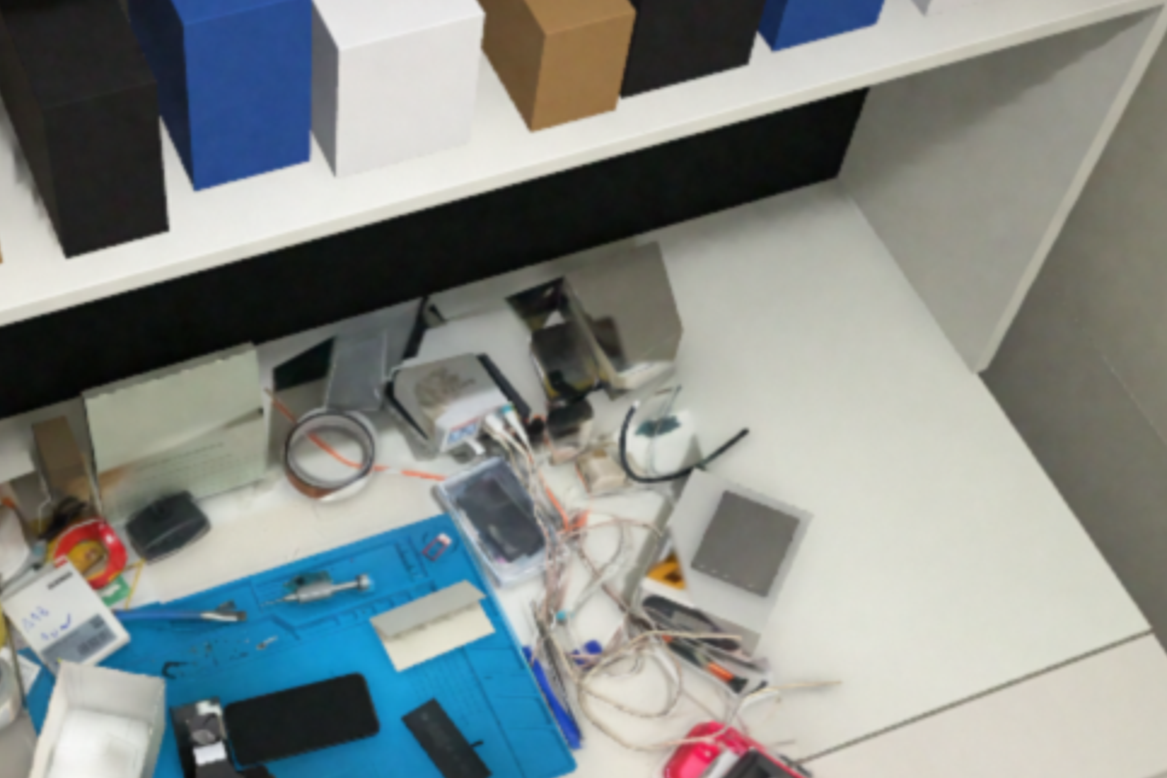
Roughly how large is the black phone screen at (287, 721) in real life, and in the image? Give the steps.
Physical span: about 13.4 cm
Opposite edges: (229, 736), (369, 701)
Span in the image = sqrt((369 - 229)^2 + (736 - 701)^2) = 144 px
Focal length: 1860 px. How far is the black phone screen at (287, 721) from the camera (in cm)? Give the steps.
Distance = focal length * physical span / span in the image = 1860 * 13.4 / 144 = 173.1 cm
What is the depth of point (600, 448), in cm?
190.1
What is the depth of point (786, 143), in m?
2.04
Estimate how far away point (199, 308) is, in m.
1.88
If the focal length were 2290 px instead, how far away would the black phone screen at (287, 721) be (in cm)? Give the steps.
Distance = focal length * physical span / span in the image = 2290 * 13.4 / 144 = 213.1 cm
